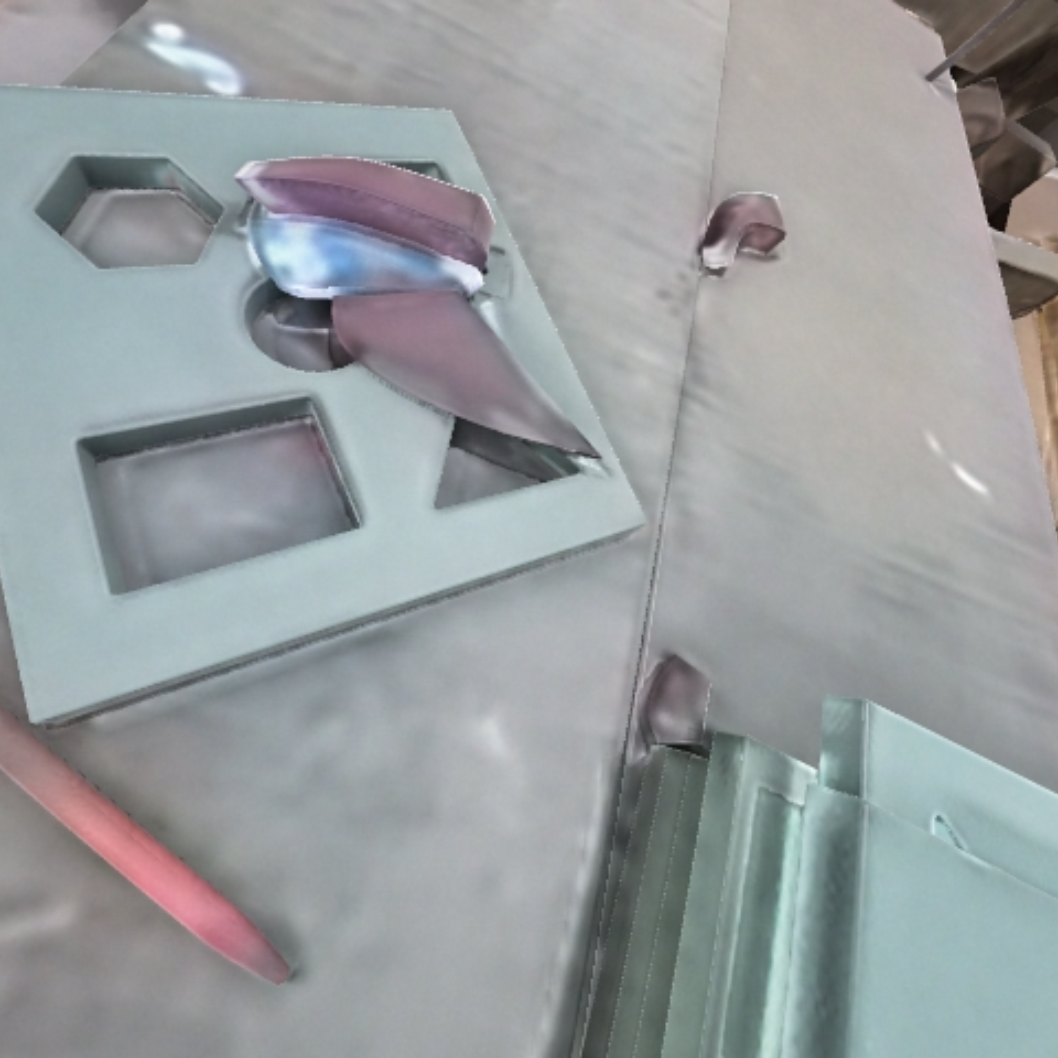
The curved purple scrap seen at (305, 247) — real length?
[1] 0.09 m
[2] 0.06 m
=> 2
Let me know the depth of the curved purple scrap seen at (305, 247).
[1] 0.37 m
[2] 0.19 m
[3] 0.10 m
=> 3
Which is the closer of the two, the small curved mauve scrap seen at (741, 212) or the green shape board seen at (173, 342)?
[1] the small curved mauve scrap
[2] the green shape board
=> 2
